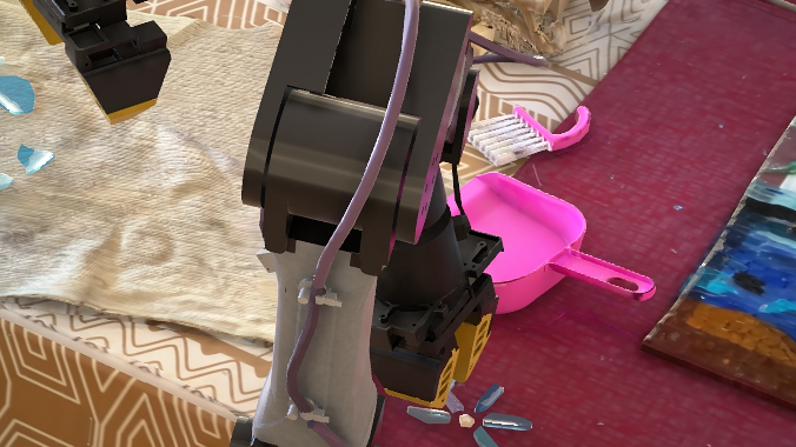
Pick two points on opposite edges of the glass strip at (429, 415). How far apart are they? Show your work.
Actual size ≈ 2.7 cm
Endpoints: (407, 413), (449, 418)
Size in the image = √((449 - 407)² + (418 - 413)²) = 42 px
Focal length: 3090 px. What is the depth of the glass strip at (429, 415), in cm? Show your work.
Distance = focal length × actual size / size in the image = 3090 × 2.7 / 42 = 198.6 cm
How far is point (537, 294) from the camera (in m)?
2.107
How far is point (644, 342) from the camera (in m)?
2.079
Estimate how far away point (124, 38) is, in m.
1.973
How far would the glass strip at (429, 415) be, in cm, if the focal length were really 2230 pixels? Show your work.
Distance = focal length × actual size / size in the image = 2230 × 2.7 / 42 = 143.4 cm
